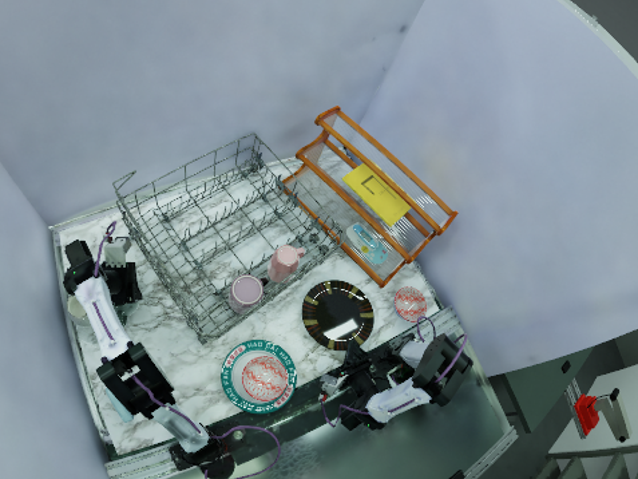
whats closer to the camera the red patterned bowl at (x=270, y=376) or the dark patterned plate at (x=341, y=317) The red patterned bowl.
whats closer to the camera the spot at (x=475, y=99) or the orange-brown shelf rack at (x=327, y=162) The spot at (x=475, y=99).
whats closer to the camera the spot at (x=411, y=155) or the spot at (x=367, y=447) The spot at (x=367, y=447).
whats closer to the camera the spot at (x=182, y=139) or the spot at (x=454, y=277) The spot at (x=182, y=139).
